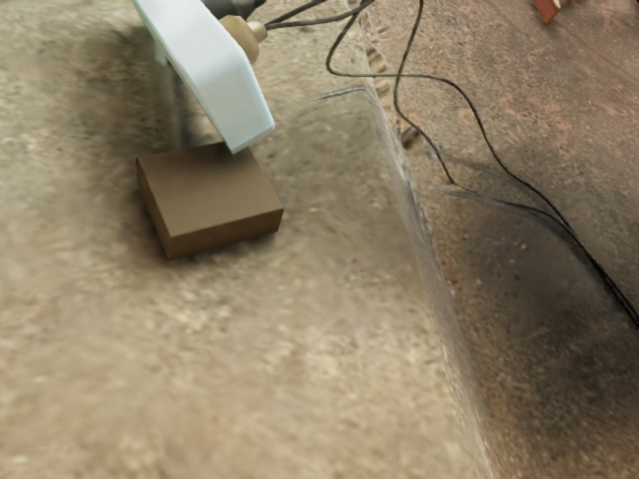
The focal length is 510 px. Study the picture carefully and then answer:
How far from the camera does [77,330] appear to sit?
0.236 m

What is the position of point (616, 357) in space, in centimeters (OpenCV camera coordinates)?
(21.5, 8.5, 37.1)

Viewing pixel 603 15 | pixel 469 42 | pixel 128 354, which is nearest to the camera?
pixel 128 354

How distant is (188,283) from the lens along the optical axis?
0.262 meters

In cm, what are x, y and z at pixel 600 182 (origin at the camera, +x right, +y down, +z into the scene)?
(27.1, -5.5, 49.4)

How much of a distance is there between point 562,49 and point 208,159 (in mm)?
538

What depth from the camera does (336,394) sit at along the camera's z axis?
24.7 cm

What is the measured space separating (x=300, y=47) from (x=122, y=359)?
27.7 cm

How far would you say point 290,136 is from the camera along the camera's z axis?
34.2 centimetres

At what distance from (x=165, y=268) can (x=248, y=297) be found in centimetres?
4.5

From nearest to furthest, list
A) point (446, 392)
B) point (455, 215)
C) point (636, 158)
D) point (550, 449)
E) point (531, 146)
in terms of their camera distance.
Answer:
point (446, 392)
point (550, 449)
point (455, 215)
point (531, 146)
point (636, 158)

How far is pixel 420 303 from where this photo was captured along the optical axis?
29.0 cm

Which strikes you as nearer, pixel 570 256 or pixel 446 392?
pixel 446 392

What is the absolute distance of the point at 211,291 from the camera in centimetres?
26.3

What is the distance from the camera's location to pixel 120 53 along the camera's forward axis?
35.0cm

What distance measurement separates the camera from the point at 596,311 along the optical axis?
0.393m

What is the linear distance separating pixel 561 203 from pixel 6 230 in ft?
1.398

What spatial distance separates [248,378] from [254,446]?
0.100 ft

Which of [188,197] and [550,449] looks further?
[550,449]

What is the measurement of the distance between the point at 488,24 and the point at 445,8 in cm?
5.6

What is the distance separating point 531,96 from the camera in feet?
1.816

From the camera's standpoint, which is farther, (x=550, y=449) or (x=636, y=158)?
(x=636, y=158)

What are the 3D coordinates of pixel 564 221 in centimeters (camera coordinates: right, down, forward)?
(20.9, -1.6, 43.9)
